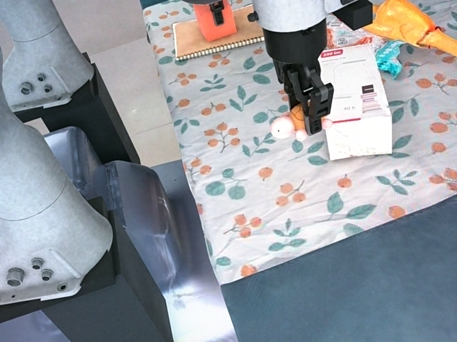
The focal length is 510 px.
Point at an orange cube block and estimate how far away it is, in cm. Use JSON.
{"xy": [206, 14], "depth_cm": 113.3}
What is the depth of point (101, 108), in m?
1.18
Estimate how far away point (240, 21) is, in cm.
121.8
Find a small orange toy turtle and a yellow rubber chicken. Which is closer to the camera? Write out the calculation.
Small orange toy turtle: pixel (287, 119), depth ≈ 69.9 cm
Yellow rubber chicken: pixel (406, 22), depth ≈ 95.4 cm
Compare the depths: 69.9 < 95.4
Closer: small orange toy turtle
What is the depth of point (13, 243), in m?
0.72
